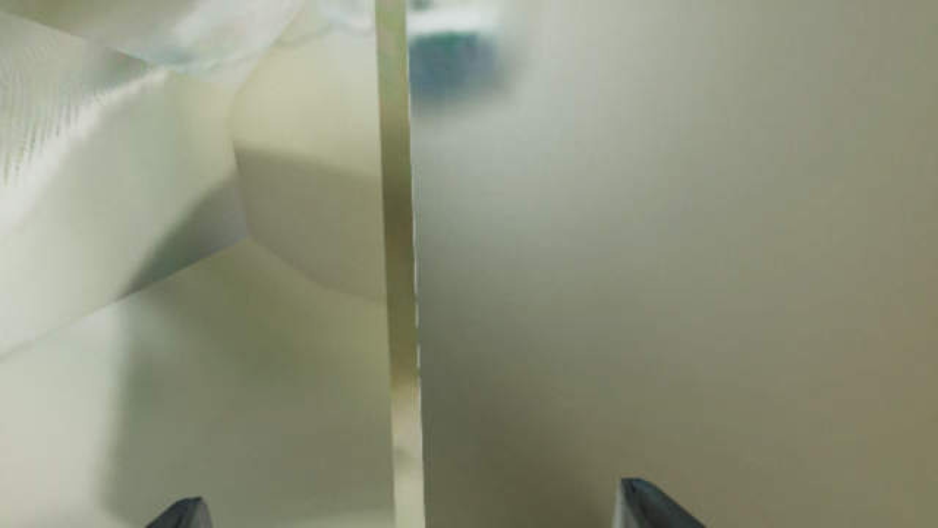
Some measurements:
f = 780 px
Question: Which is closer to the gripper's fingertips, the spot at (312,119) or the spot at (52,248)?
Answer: The spot at (52,248) is closer.

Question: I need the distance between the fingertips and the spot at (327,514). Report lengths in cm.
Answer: Close to 11.3 cm.

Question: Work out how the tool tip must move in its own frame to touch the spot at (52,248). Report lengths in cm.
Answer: It's 10.2 cm to the left, 2.1 cm down and 13.6 cm forward.

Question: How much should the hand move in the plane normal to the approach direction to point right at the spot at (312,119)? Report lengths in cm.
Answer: The alignment correction needed for the spot at (312,119) in the gripper's own frame is 5.2 cm to the left and 3.8 cm down.

